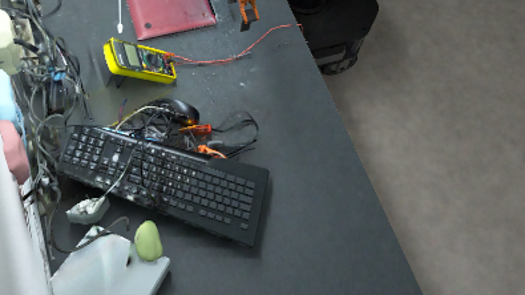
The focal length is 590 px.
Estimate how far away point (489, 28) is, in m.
2.645
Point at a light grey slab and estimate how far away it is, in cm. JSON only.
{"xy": [85, 293], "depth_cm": 120.4}
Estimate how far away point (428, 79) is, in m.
2.490
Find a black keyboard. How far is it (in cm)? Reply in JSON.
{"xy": [217, 185], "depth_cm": 134.6}
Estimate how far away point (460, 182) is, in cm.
227.9
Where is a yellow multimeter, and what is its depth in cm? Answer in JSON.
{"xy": [130, 60], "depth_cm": 141.5}
